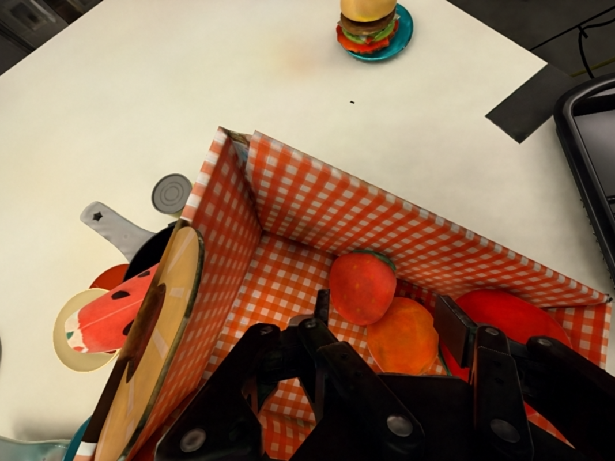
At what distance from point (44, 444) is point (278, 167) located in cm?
36.5

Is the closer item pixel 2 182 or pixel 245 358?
pixel 245 358

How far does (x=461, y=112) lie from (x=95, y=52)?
1.852ft

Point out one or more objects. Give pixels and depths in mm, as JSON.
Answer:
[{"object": "red toy fruit", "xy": [370, 295], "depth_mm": 168}]

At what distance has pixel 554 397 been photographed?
0.099 meters

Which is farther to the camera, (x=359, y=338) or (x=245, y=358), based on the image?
(x=359, y=338)

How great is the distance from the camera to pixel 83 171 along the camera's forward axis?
39.7 cm

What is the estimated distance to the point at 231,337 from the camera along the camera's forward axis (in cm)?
20.0

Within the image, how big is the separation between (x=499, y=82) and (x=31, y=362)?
0.639 metres

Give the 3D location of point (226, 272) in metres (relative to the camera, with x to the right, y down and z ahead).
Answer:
(-0.048, 0.026, 0.165)

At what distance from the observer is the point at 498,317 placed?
0.512 feet

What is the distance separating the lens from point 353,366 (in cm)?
8.2

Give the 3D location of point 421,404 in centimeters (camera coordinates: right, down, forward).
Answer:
(3.5, 5.2, 7.6)

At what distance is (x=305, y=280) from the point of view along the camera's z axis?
0.212m

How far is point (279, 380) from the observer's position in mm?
111

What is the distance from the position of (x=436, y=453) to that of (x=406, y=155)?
291 millimetres

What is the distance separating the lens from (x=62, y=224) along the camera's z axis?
0.379 metres

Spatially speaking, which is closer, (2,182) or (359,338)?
(359,338)
